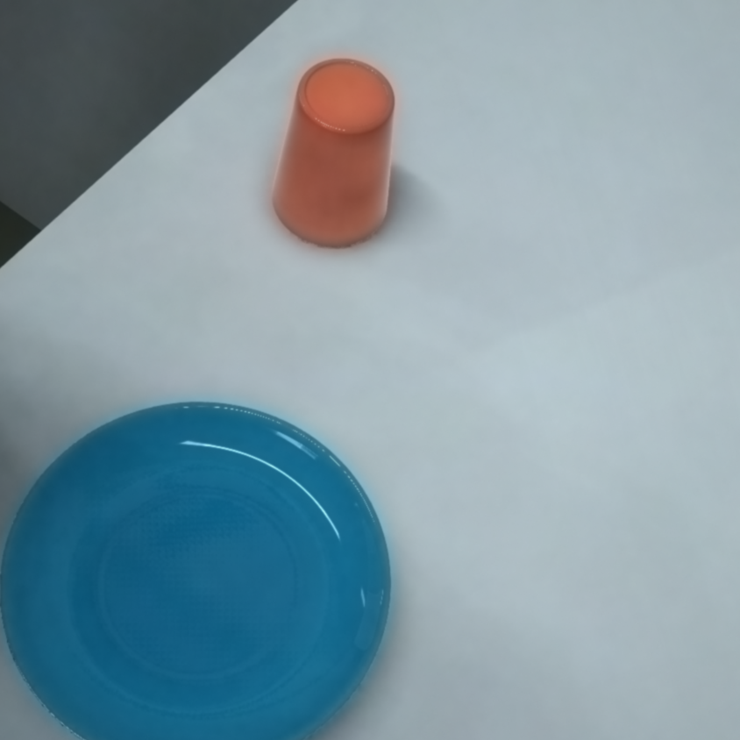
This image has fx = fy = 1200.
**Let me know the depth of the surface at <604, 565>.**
It's about 37.0 cm away.

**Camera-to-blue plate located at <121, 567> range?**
30.4 cm.

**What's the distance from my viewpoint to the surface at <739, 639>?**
About 36.3 cm.

